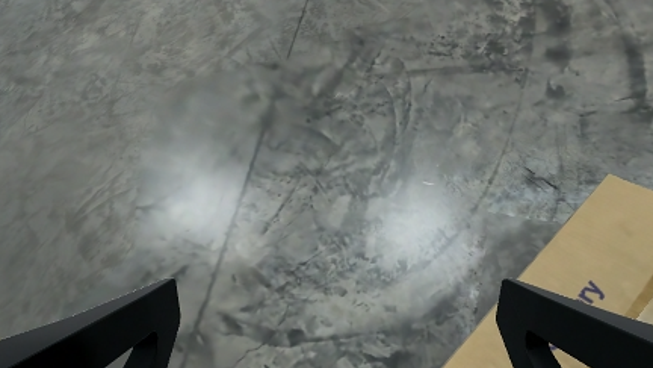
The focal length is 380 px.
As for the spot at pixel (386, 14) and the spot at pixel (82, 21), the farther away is the spot at pixel (82, 21).
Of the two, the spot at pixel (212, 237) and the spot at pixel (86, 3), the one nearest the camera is the spot at pixel (212, 237).
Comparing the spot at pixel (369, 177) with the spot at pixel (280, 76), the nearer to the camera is the spot at pixel (369, 177).
